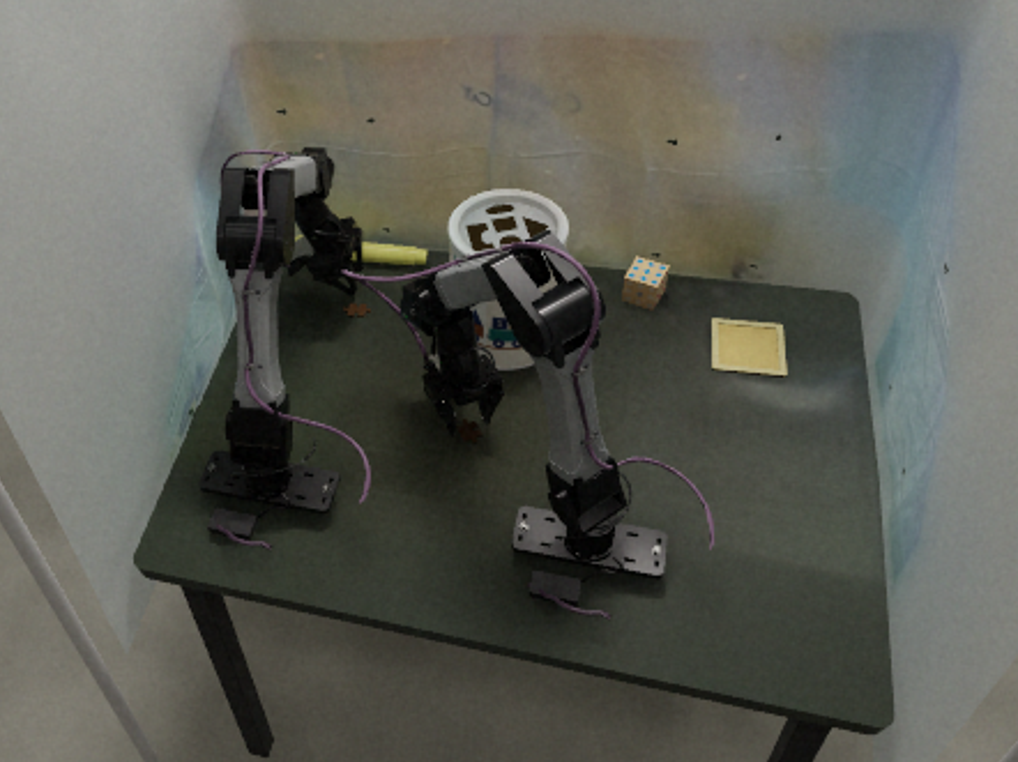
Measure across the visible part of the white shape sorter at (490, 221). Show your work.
Physical span ≈ 17.5 cm
Opposite edges: (449, 226), (563, 213)
Span in the image = sqrt((563 - 449)^2 + (226 - 213)^2) = 115 px
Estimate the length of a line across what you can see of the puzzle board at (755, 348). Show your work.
Physical span ≈ 11.1 cm
Opposite edges: (711, 344), (785, 351)
Span in the image = sqrt((785 - 711)^2 + (351 - 344)^2) = 74 px
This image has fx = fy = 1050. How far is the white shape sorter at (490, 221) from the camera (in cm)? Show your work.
Distance = focal length * physical span / span in the image = 1050 * 17.5 / 115 = 159.8 cm
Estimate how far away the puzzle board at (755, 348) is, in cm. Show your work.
Distance = focal length * physical span / span in the image = 1050 * 11.1 / 74 = 157.5 cm
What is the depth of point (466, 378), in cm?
148.5
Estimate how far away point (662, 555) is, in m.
1.38
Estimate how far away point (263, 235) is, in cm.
134.8
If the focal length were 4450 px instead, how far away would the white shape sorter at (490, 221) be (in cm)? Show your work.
Distance = focal length * physical span / span in the image = 4450 * 17.5 / 115 = 677.2 cm
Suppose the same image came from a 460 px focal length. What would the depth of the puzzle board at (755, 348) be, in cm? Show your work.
Distance = focal length * physical span / span in the image = 460 * 11.1 / 74 = 69.0 cm
